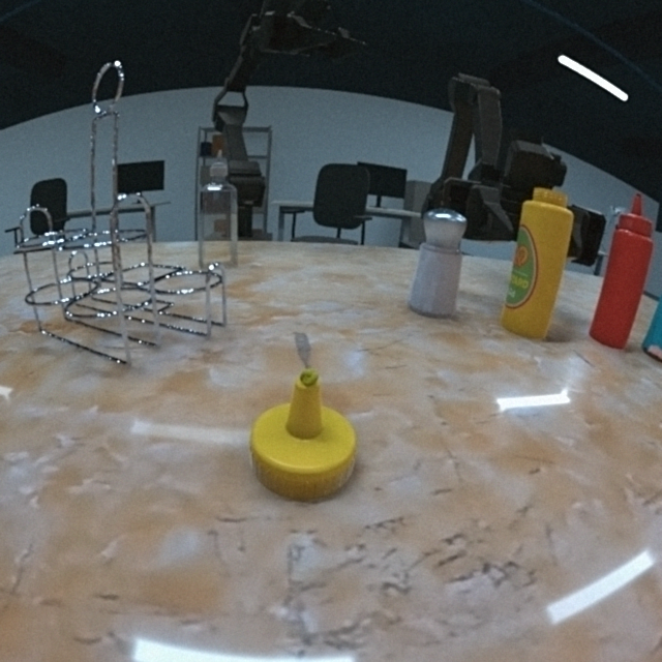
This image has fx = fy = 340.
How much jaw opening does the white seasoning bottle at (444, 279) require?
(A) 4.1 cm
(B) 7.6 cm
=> (A) 4.1 cm
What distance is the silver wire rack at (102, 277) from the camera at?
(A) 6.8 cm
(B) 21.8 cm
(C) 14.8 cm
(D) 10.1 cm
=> (B) 21.8 cm
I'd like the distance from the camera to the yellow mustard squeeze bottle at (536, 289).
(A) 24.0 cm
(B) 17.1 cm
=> (A) 24.0 cm
